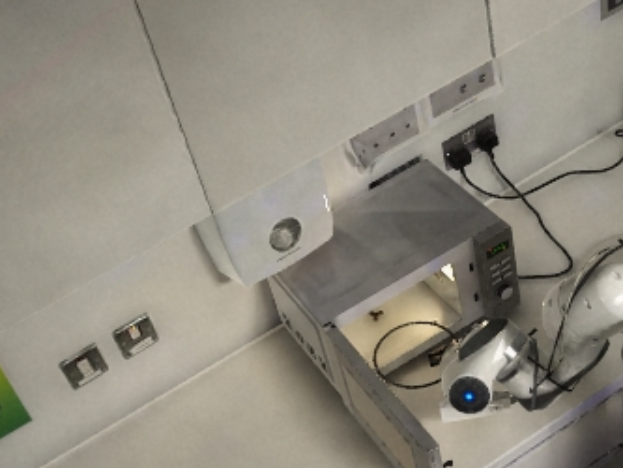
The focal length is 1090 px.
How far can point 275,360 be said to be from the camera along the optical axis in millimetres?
2417

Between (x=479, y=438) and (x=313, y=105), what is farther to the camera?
(x=479, y=438)

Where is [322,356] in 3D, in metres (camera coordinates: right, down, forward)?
(0.022, 0.250, 2.240)

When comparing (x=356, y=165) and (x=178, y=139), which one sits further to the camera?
(x=356, y=165)

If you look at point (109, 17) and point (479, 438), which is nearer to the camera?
point (109, 17)

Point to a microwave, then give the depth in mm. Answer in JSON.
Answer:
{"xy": [375, 285], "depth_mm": 2169}

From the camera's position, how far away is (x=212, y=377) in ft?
7.933

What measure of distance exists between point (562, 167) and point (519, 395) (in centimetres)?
89.2

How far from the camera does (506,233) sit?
2218 mm

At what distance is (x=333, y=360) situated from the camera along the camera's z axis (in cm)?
215.6

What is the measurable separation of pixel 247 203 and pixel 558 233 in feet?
2.713

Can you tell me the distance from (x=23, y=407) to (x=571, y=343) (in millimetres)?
1116

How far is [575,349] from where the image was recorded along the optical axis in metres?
1.753

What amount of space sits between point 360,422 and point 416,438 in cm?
34.4

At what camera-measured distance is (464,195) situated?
7.543ft

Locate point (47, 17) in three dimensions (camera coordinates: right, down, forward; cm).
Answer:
(-36.7, -30.0, 147.7)

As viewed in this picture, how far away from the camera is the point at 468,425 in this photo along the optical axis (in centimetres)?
219.6

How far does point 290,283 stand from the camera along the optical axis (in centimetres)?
221.9
